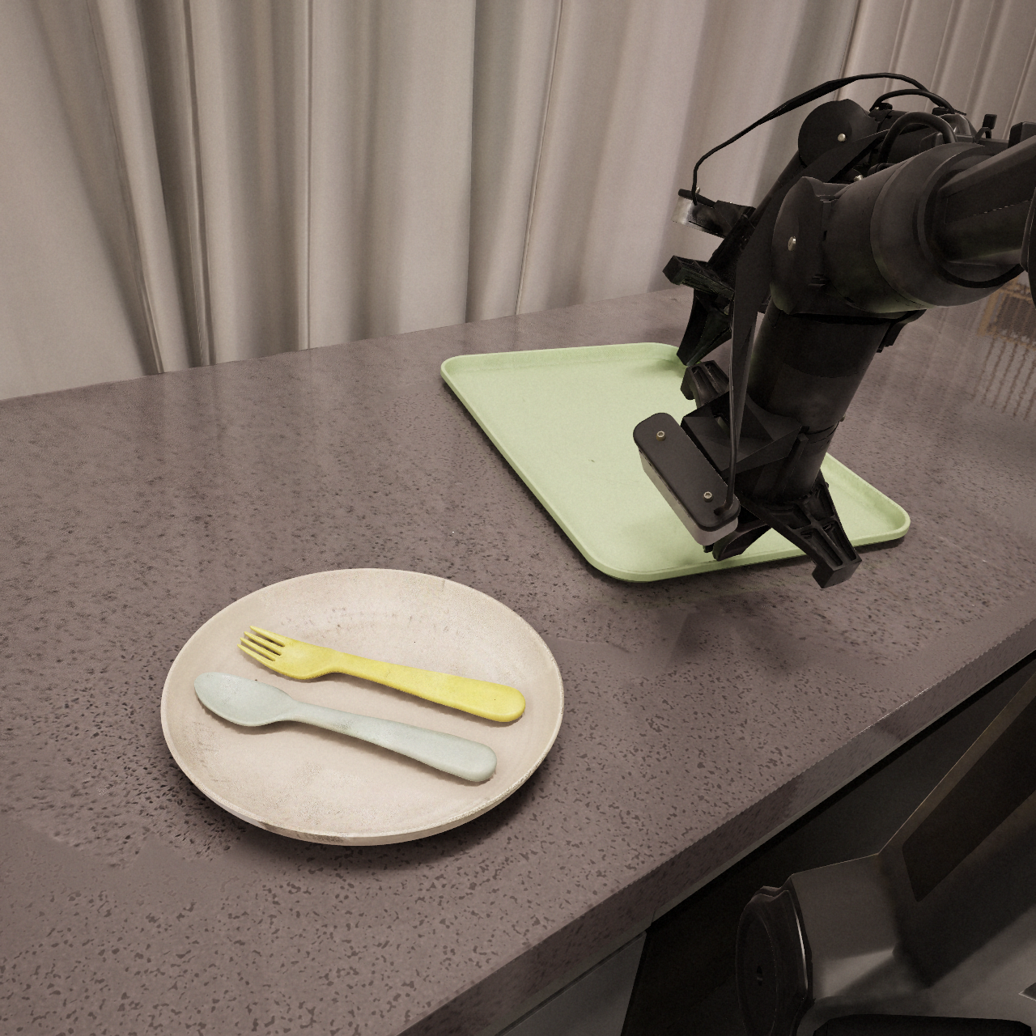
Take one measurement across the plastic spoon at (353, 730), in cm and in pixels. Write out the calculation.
True size ≈ 15.8 cm
Edge pixels: (194, 688), (495, 768)
Size in the image = √((495 - 194)² + (768 - 688)²) = 311 px
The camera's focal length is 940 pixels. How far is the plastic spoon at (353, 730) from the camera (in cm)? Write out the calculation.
Distance = focal length · true size / size in the image = 940 · 15.8 / 311 = 47.8 cm
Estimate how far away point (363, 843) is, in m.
0.397
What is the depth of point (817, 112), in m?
0.778
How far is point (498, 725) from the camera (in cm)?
48.8
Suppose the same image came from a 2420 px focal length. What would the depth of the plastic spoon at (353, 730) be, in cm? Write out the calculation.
Distance = focal length · true size / size in the image = 2420 · 15.8 / 311 = 122.9 cm
